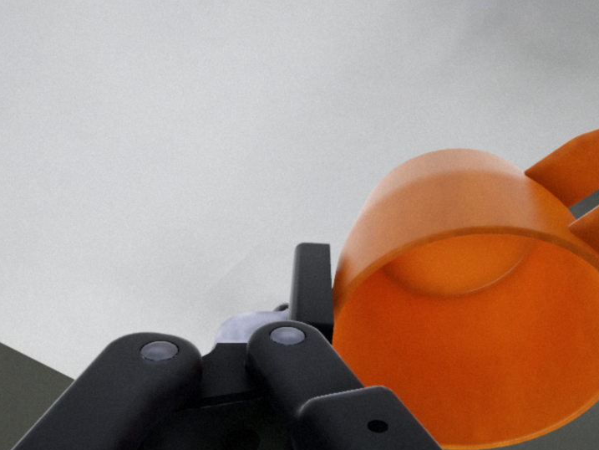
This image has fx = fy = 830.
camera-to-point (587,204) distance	1182 millimeters
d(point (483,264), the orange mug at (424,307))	16 millimeters
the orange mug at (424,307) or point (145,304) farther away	Point (145,304)
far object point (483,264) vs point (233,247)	Point (233,247)
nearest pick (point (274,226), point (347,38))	Point (347,38)
